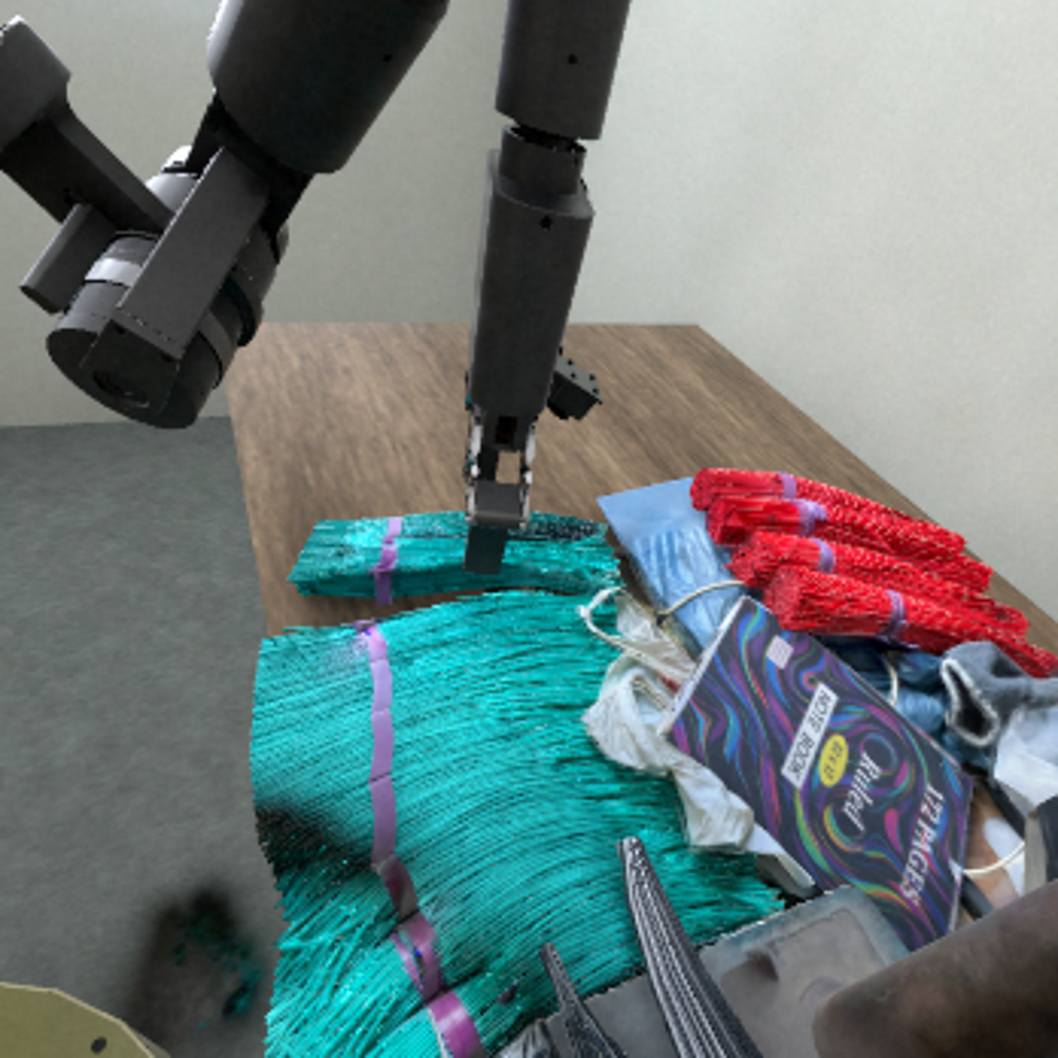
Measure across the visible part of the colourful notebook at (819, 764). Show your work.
True span ≈ 22.6 cm
Endpoints: (705, 659), (954, 888)
Span in pixels = √((954 − 705)² + (888 − 659)²) = 338 px
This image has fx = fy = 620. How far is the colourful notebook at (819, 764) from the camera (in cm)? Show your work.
Distance from the camera = focal length × true span / span in pixels = 620 × 22.6 / 338 = 41.5 cm
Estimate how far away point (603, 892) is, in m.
0.358
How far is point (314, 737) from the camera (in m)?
0.396
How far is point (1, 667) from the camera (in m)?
1.196
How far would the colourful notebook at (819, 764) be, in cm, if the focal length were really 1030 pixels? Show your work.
Distance from the camera = focal length × true span / span in pixels = 1030 × 22.6 / 338 = 68.9 cm
